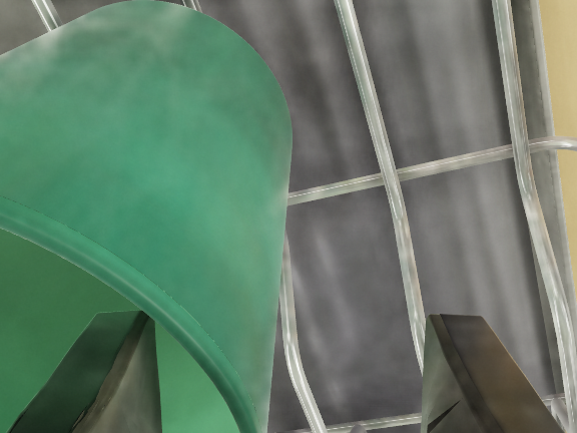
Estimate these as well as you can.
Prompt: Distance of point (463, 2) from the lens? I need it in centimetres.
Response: approximately 15 centimeters

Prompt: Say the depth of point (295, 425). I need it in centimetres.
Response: approximately 23 centimeters

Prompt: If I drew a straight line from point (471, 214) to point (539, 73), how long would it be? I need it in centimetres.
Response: approximately 4 centimeters

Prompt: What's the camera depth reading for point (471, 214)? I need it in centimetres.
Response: approximately 18 centimeters

